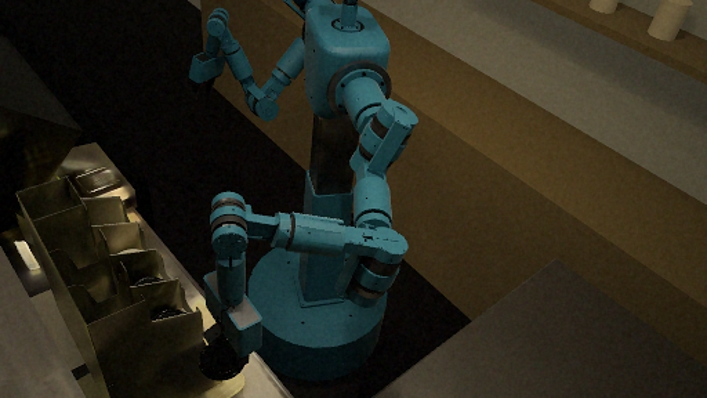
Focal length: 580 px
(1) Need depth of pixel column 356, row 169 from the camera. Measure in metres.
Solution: 1.38 meters.
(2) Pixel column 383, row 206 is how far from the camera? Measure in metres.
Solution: 1.21 meters.
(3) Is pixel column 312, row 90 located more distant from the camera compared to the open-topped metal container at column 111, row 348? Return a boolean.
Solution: True
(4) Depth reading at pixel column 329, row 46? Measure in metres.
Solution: 1.49 meters.
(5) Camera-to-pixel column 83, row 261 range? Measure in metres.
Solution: 1.29 meters.
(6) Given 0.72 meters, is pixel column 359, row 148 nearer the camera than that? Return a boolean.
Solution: False
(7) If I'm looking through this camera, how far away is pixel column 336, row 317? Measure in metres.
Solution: 2.22 meters.
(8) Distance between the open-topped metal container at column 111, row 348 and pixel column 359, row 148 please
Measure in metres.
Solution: 0.69 meters.
